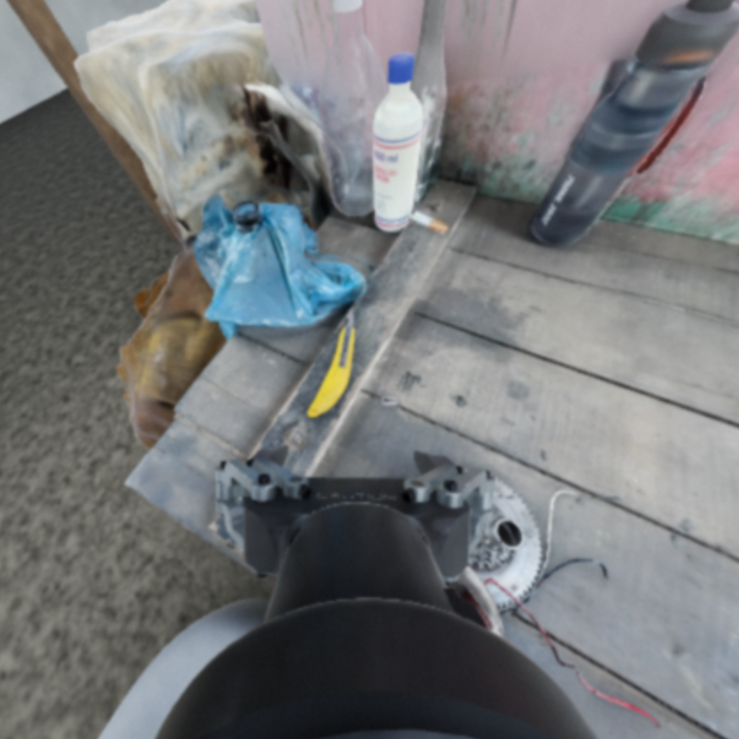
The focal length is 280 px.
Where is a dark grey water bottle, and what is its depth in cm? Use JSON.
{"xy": [579, 184], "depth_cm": 34.9}
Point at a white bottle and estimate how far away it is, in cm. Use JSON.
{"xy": [393, 149], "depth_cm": 36.2}
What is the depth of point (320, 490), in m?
0.124
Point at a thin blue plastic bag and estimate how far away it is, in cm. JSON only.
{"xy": [232, 255], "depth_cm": 42.2}
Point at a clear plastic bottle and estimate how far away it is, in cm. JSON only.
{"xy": [338, 96], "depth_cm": 35.0}
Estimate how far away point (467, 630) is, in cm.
3.7
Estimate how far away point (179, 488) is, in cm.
32.3
